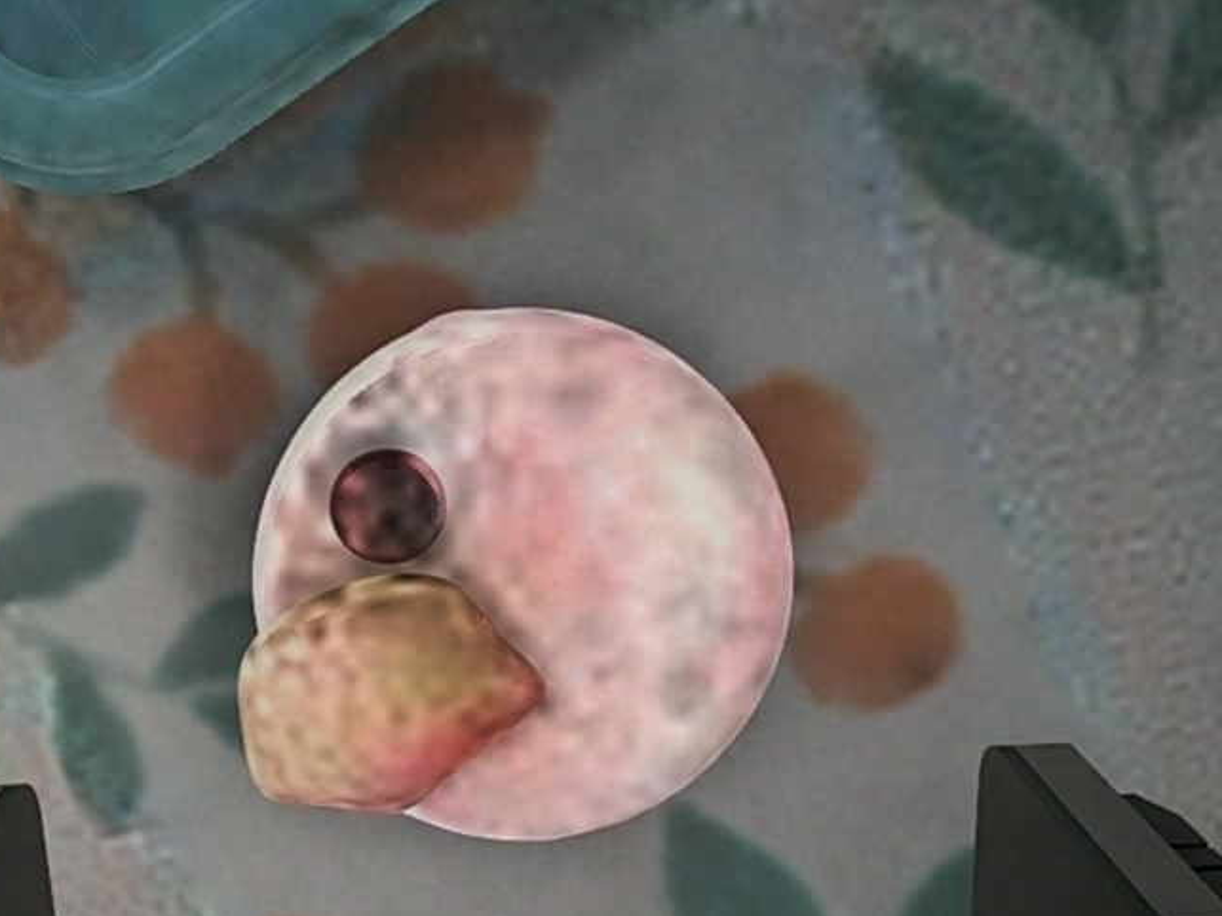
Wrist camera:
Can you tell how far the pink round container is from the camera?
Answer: 188 mm
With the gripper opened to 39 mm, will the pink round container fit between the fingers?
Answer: no
